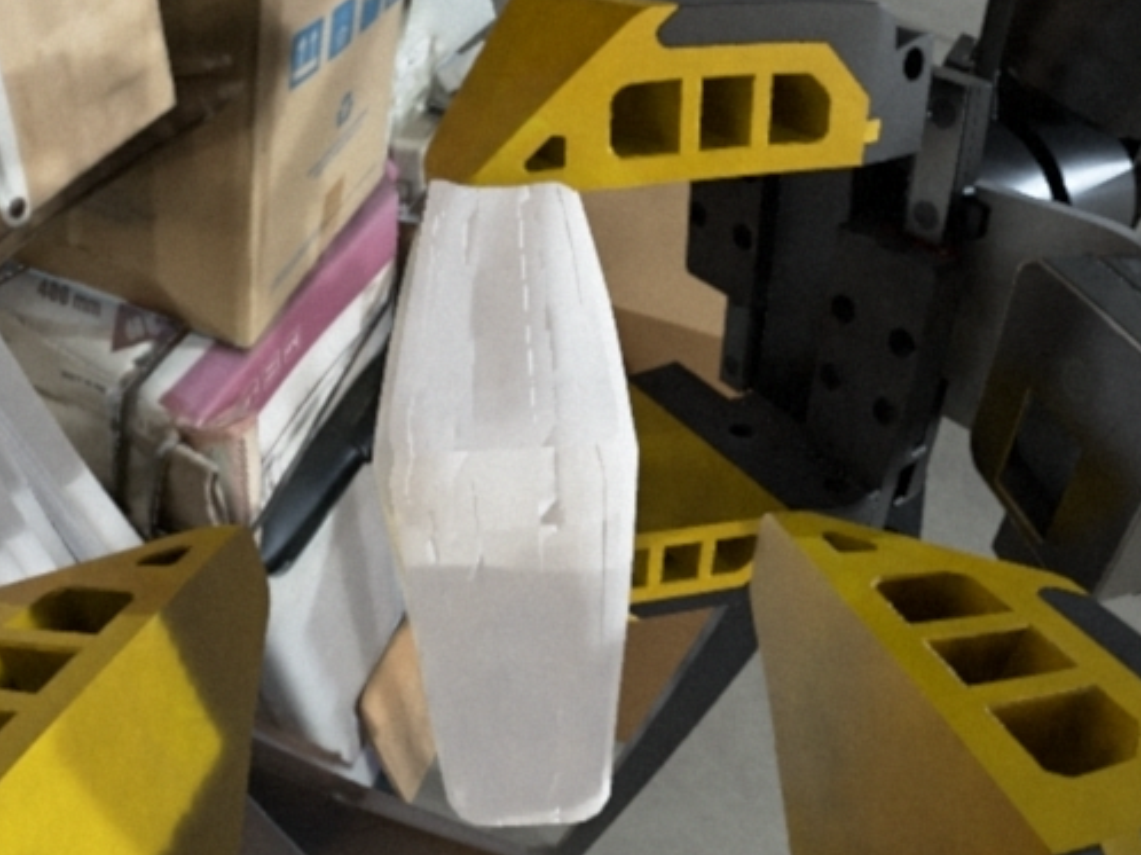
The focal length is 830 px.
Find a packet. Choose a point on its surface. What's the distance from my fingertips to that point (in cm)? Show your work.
Where the fingertips would meet: pixel (500, 554), depth ≈ 10.0 cm
Packet: pixel (489, 365), depth ≈ 7.5 cm
Ahead = object depth - fingertip depth = 7.5 - 10.0 = -2.5 cm
Right of the fingertips ≈ 0.0 cm
Down from the fingertips ≈ -2.1 cm
Straight-line distance = sqrt(ahead^2 + right^2 + down^2) = sqrt((-2.5)^2 + 0.0^2 + (-2.1)^2) = 3.3 cm
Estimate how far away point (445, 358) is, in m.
0.077
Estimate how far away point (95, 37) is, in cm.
23.6
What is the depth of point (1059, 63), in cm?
15.3
